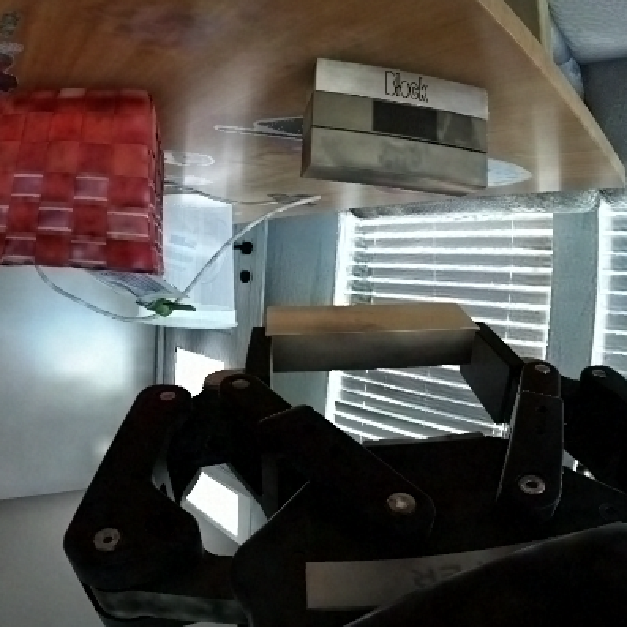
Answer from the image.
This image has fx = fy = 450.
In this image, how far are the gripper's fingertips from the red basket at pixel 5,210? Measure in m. 0.172 m
